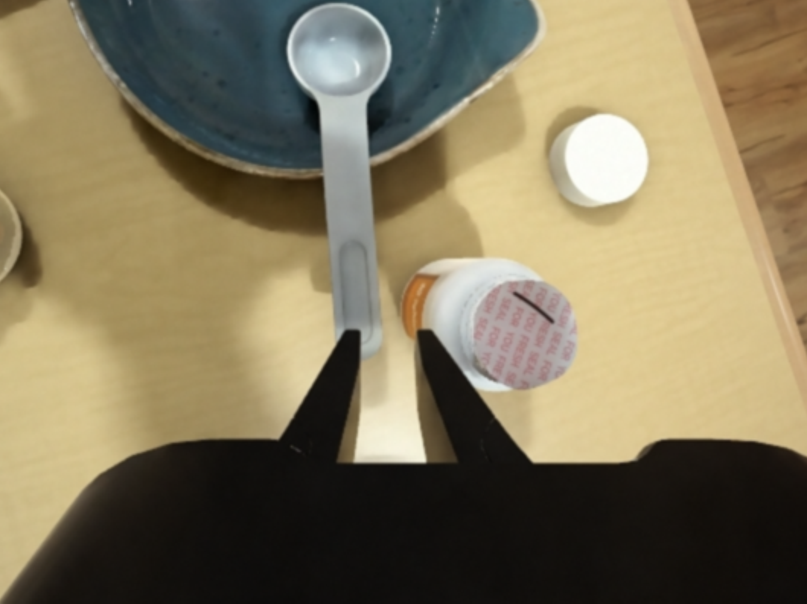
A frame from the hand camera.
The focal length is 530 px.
Which is nearer the gripper: the white bottle @ (530,338), or the grey spoon @ (340,46)?
The white bottle — that one's closer.
Distance between end-effector fingertips and the white bottle cap @ (612,155)?
roughly 7.0 in
Is the surface at (22,232) located on the left relative to the gripper in this image? Reply YES or NO.
YES.
Depth estimate for the surface at (579,87), please.
Roughly 10.9 in from the viewpoint.
What's the along-axis gap between the gripper tips and the surface at (22,232)?
Close to 3.8 in.
right shift needed to reach the surface at (579,87)? Reply YES or NO.
YES.
